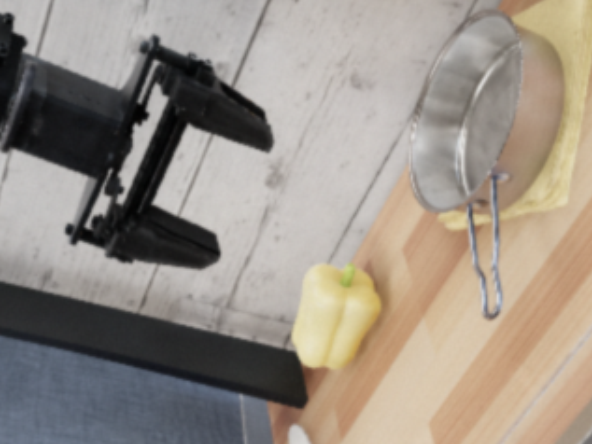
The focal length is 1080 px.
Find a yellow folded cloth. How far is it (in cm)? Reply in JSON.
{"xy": [574, 19], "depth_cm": 49.5}
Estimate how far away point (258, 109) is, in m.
0.48
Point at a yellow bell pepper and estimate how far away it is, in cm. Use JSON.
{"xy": [352, 293], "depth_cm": 63.0}
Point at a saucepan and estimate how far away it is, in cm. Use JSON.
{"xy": [501, 135], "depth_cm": 53.6}
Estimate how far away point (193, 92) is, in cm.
44.8
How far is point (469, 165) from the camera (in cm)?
56.0
